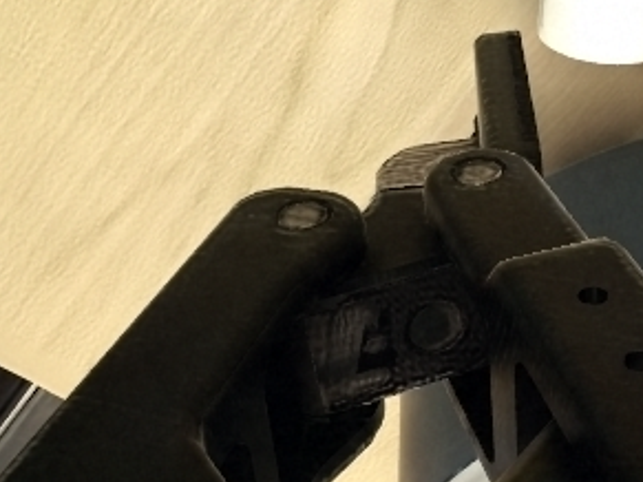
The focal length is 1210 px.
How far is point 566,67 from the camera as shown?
0.300 meters

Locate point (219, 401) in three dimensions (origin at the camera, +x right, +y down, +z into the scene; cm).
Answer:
(-0.8, 1.3, 10.1)

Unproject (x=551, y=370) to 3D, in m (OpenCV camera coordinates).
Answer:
(0.017, 0.010, 0.091)

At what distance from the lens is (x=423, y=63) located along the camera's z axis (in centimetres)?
30.3

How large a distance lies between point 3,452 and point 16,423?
5.3cm

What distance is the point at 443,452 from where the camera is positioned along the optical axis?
0.259 metres

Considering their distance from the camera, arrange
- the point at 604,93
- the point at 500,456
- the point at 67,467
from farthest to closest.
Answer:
the point at 604,93
the point at 500,456
the point at 67,467

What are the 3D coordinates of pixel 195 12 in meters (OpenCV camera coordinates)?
(-0.030, -0.056, 0.300)

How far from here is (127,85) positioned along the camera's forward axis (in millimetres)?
312

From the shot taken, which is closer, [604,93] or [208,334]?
[208,334]

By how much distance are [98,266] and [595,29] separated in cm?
15.5

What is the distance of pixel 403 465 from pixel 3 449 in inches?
53.45

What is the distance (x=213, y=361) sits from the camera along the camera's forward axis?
0.336ft

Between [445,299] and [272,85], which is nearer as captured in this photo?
[445,299]

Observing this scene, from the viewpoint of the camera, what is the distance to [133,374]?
10.2 cm

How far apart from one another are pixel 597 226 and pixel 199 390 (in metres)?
0.197

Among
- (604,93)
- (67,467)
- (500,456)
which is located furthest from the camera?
(604,93)

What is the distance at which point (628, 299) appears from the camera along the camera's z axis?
0.095m

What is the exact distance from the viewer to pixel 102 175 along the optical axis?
327 mm

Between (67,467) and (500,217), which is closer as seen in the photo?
(67,467)

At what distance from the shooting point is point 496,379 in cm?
10.9

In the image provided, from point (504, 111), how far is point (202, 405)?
2.33 inches

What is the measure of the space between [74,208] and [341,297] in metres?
0.224
